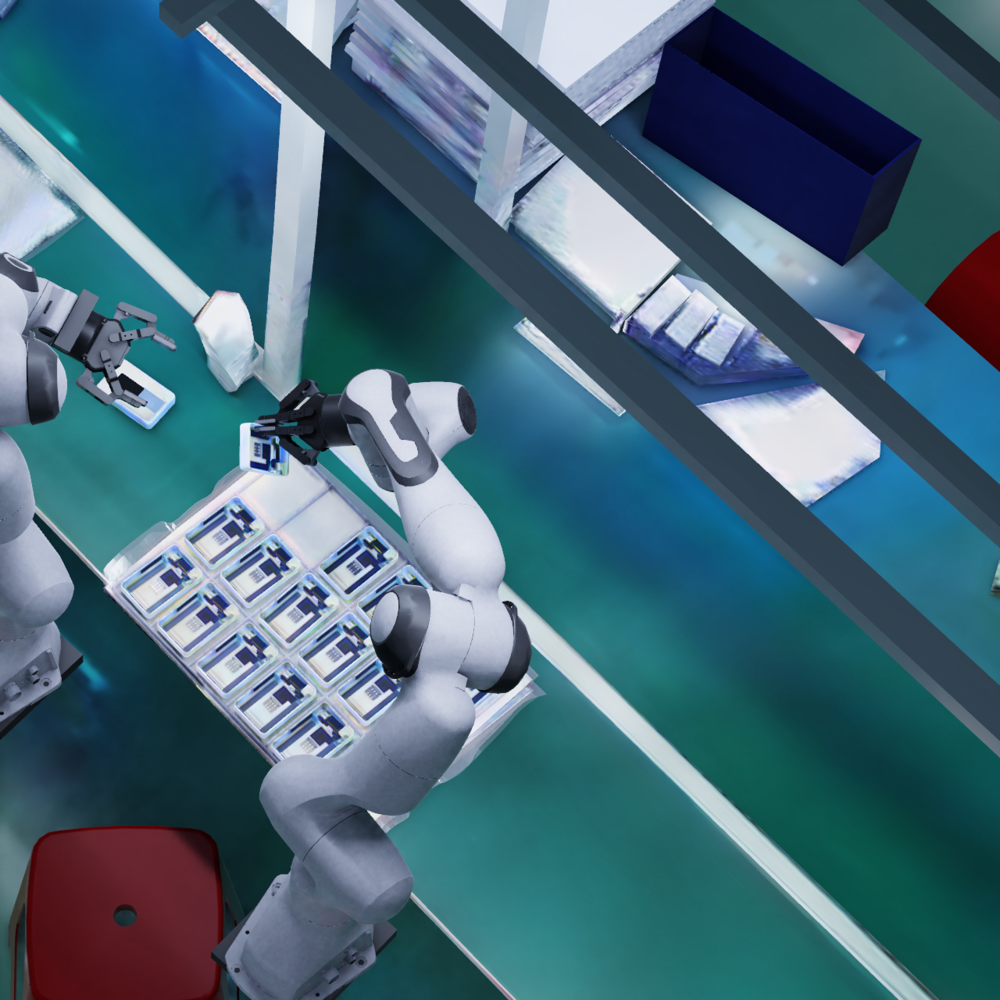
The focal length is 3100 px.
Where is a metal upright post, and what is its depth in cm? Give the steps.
Position in the image: (290, 229)
Edge pixels: (272, 244), (314, 248)
Size in pixels = sqrt((314 - 272)**2 + (248 - 244)**2) = 42 px
Actual size ~ 6.0 cm
Distance = focal length * actual size / size in pixels = 3100 * 6.0 / 42 = 442.9 cm
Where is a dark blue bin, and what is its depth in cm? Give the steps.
Position in the image: (737, 87)
Edge pixels: (660, 61), (894, 210)
Size in pixels = sqrt((894 - 660)**2 + (210 - 61)**2) = 277 px
Actual size ~ 44.5 cm
Distance = focal length * actual size / size in pixels = 3100 * 44.5 / 277 = 498.0 cm
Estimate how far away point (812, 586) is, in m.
4.759
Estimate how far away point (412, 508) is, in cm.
407.8
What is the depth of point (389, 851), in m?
4.058
